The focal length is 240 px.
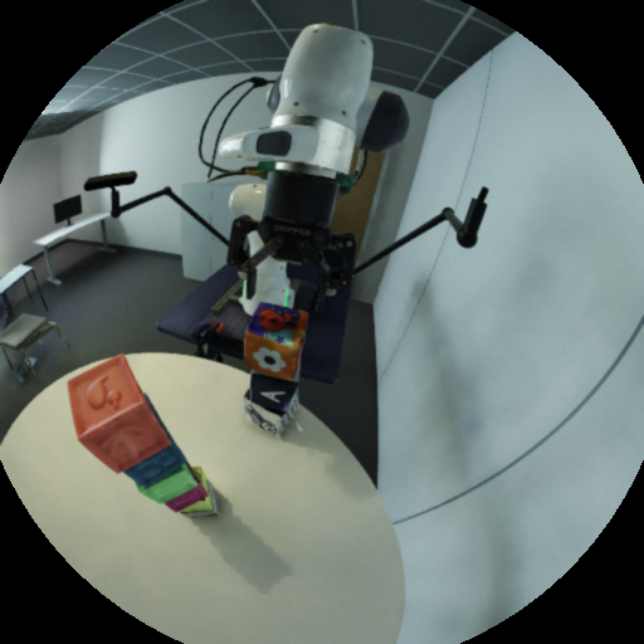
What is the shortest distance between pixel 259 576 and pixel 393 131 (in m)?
0.654

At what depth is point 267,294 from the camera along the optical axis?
2.282ft

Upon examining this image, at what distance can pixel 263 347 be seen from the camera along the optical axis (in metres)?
0.316

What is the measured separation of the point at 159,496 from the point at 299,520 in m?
0.247

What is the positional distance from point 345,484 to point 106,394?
0.412 meters

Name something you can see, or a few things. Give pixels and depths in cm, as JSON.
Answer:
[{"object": "green cube", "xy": [169, 488], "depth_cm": 16.8}, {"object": "colourful patterned cube", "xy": [271, 344], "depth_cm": 30.9}, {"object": "zebra patterned cube", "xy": [267, 393], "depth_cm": 37.0}, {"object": "orange-red cube", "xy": [120, 440], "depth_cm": 10.5}, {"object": "black white cube", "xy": [278, 419], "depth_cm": 39.4}]

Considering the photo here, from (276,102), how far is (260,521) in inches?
23.07

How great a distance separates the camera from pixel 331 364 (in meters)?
0.689

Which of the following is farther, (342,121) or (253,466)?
(253,466)

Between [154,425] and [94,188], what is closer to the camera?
[154,425]

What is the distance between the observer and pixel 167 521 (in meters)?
0.240

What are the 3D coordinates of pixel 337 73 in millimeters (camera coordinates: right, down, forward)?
(14, -215, 129)

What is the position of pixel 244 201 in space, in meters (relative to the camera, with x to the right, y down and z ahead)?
(-0.197, -0.306, 0.541)

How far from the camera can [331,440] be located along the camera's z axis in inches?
17.69

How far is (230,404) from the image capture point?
47.0cm

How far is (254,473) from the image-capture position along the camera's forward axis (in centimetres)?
36.2

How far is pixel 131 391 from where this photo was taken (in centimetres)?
11.6

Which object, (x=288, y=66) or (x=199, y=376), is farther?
(x=199, y=376)
